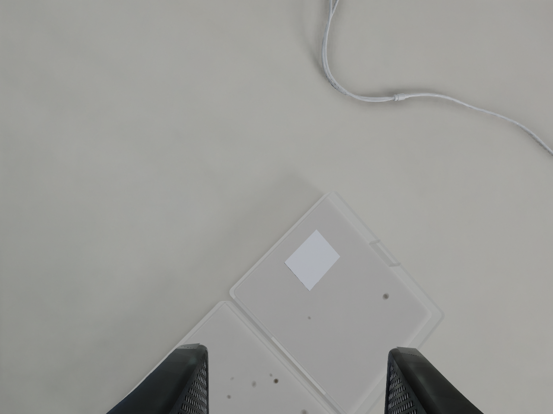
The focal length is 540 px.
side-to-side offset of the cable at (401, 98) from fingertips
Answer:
right 7.3 centimeters
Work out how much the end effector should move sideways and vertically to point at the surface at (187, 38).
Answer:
left 6.7 centimeters / up 7.4 centimeters
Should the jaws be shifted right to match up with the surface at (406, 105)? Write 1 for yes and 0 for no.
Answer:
1
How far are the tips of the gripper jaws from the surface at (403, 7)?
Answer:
33.6 centimeters
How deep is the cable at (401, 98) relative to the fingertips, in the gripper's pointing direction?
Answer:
27.4 centimeters
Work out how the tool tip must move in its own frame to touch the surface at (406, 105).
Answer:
right 7.8 centimeters / up 2.9 centimeters / forward 28.0 centimeters
